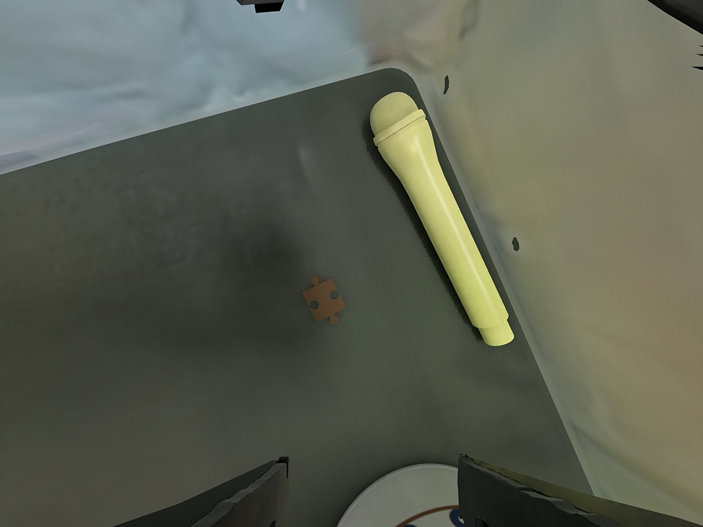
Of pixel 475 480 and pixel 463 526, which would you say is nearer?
pixel 475 480

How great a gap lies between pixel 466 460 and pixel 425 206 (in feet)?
0.638

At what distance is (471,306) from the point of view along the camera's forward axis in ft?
0.763

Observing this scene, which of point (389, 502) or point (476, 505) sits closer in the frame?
point (476, 505)

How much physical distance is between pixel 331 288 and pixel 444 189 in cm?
13.2

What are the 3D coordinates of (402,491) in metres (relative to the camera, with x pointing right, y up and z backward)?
(0.041, -0.182, -0.208)

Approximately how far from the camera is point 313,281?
238 millimetres

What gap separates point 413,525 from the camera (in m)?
0.179

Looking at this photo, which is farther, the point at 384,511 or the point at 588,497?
the point at 384,511

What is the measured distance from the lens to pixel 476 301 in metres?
0.228

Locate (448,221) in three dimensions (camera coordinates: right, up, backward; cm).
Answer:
(8.3, 3.6, -22.4)

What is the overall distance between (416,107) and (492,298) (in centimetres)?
17.8

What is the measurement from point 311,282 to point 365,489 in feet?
0.609

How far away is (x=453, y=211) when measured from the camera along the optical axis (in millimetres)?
225

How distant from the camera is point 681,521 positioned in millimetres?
33

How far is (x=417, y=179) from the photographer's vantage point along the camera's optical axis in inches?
8.91

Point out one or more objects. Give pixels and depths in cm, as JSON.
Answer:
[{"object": "yellow toy microphone", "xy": [469, 271], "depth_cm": 22.6}]

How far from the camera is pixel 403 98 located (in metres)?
0.221
